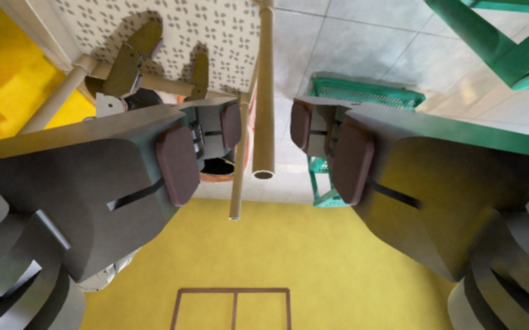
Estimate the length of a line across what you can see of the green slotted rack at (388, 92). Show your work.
Physical size ≈ 60.1 cm
Edges: (312, 85), (423, 101)
Apparent size = √((423 - 312)² + (101 - 85)²) = 112 px
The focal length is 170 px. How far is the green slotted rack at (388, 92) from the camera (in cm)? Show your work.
Depth = focal length · physical size / apparent size = 170 · 60.1 / 112 = 91.2 cm
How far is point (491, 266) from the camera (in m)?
0.032
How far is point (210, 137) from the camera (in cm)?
10.7
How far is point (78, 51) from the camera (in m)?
0.309
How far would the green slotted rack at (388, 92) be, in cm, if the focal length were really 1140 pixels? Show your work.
Depth = focal length · physical size / apparent size = 1140 · 60.1 / 112 = 611.7 cm
